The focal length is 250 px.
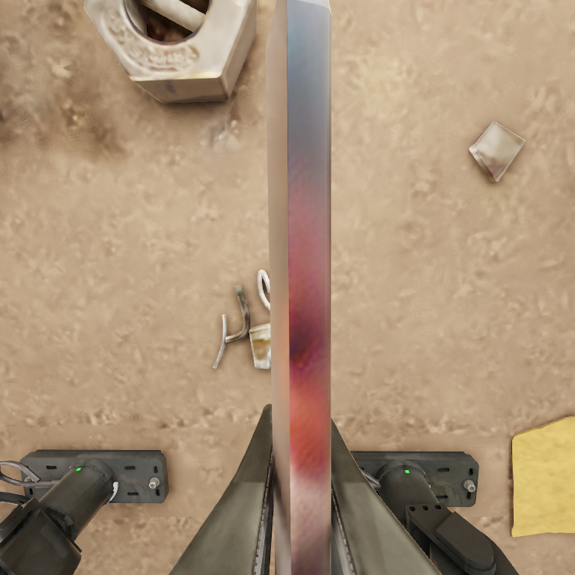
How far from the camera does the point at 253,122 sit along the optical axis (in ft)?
0.961

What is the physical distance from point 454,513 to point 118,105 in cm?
57.1

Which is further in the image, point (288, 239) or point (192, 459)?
point (192, 459)

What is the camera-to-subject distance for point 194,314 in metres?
0.325

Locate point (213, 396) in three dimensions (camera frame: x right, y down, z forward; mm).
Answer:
(-101, 149, 339)

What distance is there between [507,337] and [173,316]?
431 millimetres

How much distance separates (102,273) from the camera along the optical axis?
322mm

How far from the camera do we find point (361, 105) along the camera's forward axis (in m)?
0.287

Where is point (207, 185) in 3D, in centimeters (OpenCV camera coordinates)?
(-9.8, -12.5, 30.4)

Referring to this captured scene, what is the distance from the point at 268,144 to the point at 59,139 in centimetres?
38.5

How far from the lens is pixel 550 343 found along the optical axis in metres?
0.317

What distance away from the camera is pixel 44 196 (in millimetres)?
311

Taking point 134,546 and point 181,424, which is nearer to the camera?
point 181,424

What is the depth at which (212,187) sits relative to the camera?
0.304 metres

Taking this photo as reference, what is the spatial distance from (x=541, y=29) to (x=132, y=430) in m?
0.698

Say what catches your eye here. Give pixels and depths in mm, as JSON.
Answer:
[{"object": "dark bent rod", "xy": [231, 338], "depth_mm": 319}, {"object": "long thin plate", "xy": [296, 179], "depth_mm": 45}, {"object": "small flat block", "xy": [493, 150], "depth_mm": 282}]

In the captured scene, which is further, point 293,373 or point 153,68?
point 153,68

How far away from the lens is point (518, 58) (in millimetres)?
277
